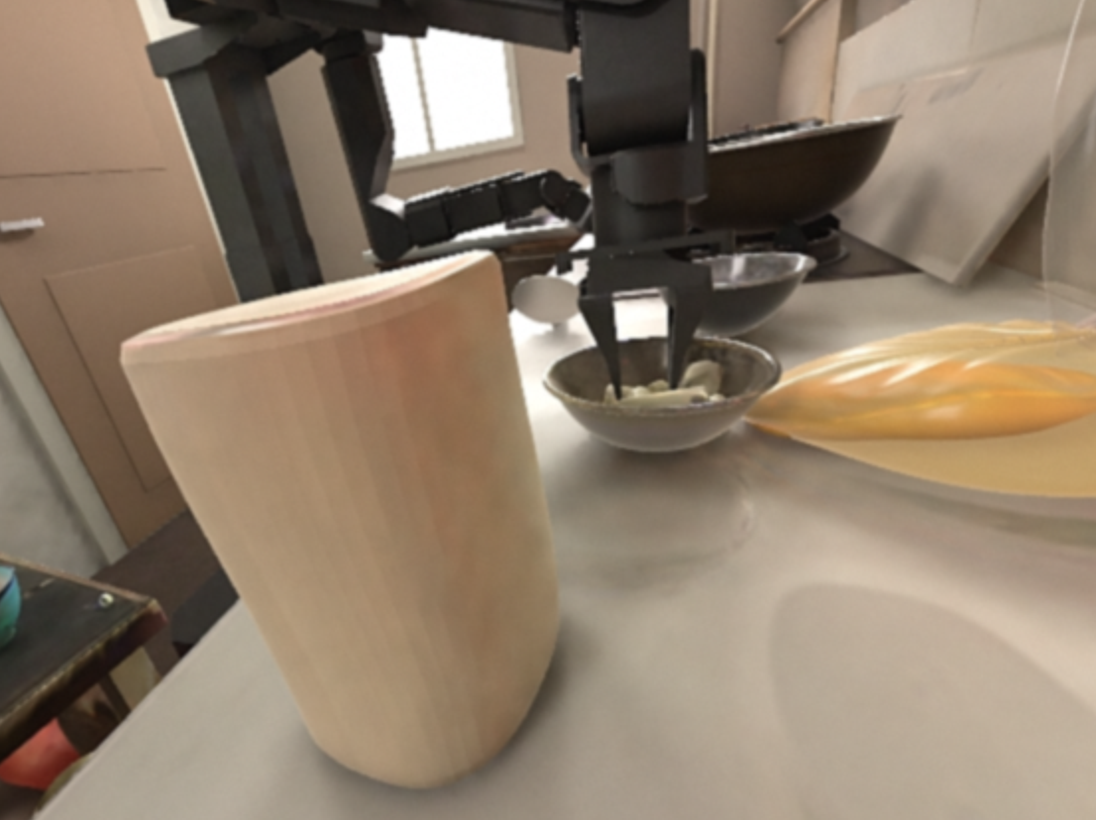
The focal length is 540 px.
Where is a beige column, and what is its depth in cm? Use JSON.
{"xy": [375, 541], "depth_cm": 13.2}
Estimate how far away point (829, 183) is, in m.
0.659
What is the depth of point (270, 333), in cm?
10.7
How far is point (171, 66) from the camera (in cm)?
75.4
